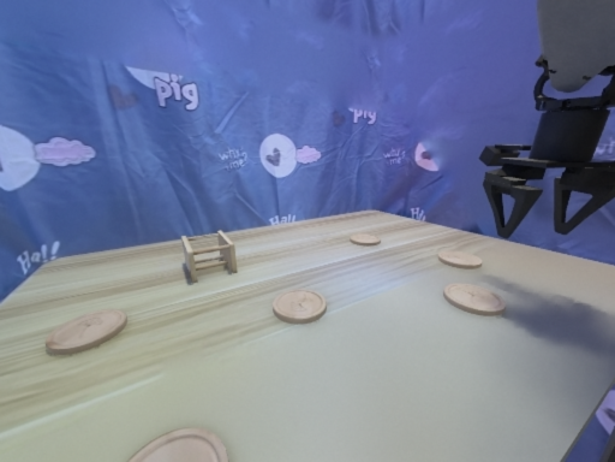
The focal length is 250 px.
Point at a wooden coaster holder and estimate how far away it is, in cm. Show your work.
Location: (190, 261)
Endpoints: (185, 260), (235, 251)
Size in pixels = √((235 − 185)² + (260 − 251)²) = 51 px
Physical size ≈ 8.8 cm
Depth = focal length × physical size / size in pixels = 250 × 8.8 / 51 = 43.1 cm
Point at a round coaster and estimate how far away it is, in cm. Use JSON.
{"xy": [470, 261], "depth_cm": 50.1}
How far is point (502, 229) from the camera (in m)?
0.336
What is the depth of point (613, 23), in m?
0.199
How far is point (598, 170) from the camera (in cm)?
28.8
